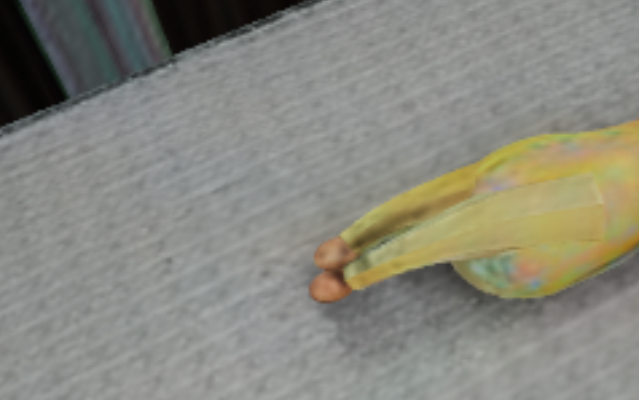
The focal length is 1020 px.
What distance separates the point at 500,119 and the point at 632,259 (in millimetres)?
61

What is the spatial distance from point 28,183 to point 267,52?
81 mm

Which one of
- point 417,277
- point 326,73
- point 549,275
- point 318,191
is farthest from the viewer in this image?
point 326,73

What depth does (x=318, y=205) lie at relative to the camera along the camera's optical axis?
280 millimetres

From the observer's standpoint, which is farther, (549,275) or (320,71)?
(320,71)

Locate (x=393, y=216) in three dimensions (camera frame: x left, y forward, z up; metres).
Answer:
(-0.017, 0.240, -0.004)

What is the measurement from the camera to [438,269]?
259mm

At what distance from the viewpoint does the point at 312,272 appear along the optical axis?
0.871ft

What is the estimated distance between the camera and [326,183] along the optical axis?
0.932 ft

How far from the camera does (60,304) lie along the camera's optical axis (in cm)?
27.3

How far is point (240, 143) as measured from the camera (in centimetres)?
30.0

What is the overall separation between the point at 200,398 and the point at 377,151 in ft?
0.286

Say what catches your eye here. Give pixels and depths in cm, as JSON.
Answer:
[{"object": "yellow rubber chicken", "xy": [524, 221], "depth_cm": 23.1}]

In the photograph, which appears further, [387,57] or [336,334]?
[387,57]

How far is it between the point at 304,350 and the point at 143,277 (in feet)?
0.167

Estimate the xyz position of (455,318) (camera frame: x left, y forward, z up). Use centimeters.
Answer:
(-3.3, 24.9, -2.9)

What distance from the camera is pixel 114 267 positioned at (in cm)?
27.8

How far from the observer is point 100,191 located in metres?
0.297
